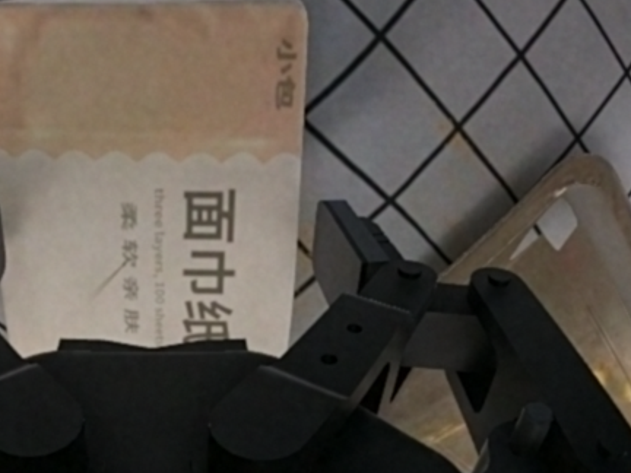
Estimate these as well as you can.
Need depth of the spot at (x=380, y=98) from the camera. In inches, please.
7.8 inches
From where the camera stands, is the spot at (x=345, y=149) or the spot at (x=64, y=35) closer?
the spot at (x=64, y=35)
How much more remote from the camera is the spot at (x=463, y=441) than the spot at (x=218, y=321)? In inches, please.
4.5 inches
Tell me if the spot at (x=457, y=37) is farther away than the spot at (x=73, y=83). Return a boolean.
true
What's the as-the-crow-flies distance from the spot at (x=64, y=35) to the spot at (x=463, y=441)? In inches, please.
10.5 inches
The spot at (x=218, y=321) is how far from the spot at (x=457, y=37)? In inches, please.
5.2 inches
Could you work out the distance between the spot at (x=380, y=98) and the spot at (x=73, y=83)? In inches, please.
4.3 inches
